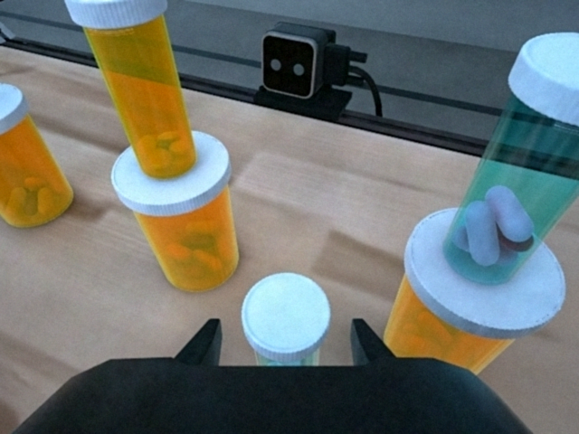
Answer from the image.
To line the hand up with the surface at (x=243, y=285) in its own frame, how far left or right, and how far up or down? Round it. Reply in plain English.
You'd move 2cm left and 1cm down.
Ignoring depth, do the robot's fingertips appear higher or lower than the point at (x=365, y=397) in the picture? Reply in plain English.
In the picture, the robot's fingertips appear higher than the point at (x=365, y=397).
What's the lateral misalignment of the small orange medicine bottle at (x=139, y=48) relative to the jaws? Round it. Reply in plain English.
That's 4cm left.
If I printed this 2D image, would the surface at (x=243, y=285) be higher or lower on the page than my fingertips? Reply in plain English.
In the 2D image, the surface at (x=243, y=285) appears higher than the fingertips.
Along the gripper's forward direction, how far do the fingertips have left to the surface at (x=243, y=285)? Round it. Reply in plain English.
4cm along the approach axis.
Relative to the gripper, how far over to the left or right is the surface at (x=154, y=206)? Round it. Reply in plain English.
Probably 5cm left.
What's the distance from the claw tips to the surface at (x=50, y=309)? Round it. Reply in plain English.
12cm, roughly.
